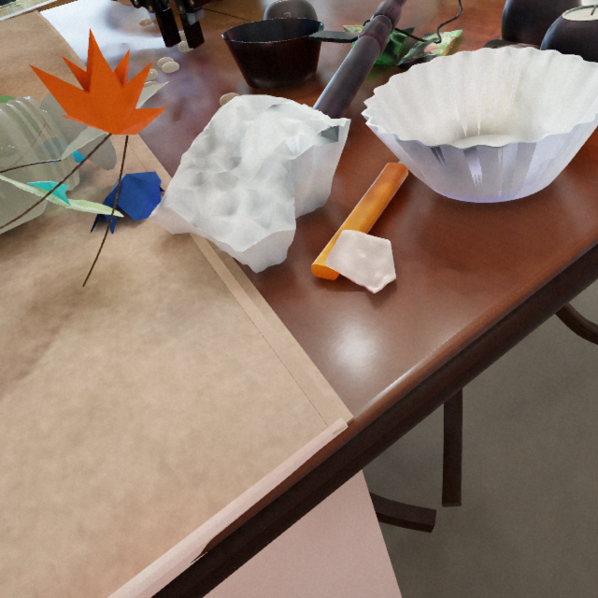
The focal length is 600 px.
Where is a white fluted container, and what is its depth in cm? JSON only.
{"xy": [508, 140], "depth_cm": 40.9}
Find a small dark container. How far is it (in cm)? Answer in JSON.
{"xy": [258, 52], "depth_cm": 52.5}
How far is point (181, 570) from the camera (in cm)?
21.7
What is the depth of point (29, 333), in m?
0.326
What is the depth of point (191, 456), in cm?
24.7
